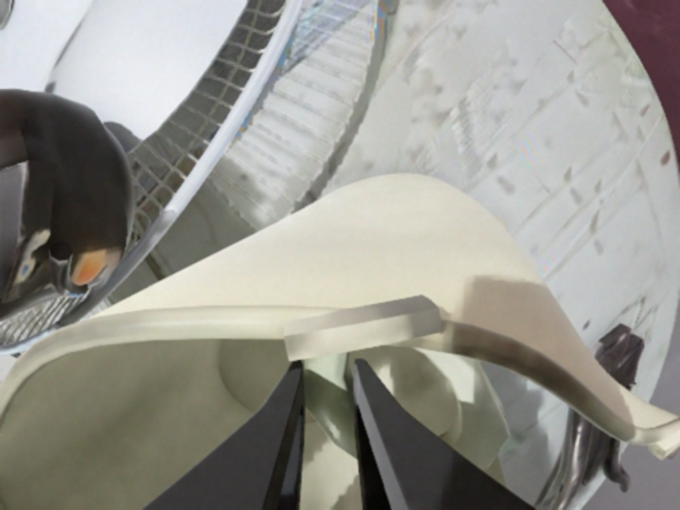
1. Is the spot at (234, 506) nearer to the point the photo was taken from than the spot at (165, 426)? Yes or no?
Yes
2. Estimate the distance between the camera and the white wire fan guard at (263, 72). (Unit: cm) Round it.
12 cm
3. What's the range from the camera to the spot at (137, 89) (cm)? Round it.
14 cm
4. Check whether the distance from the camera to the spot at (250, 351) exceeds 8 cm. Yes or no?
Yes
5. What distance separates the spot at (137, 89) from the white wire fan guard at (263, 72) (cm)? Round it.
8 cm
6. How much distance separates the camera from the spot at (295, 241) (cm)? Round it.
7 cm
7. Which is farther out, the spot at (130, 267) or the spot at (234, 396)?
The spot at (234, 396)
8. What is the distance between the spot at (234, 506) and the spot at (234, 396), measured point to point (cm)? Round it.
18 cm
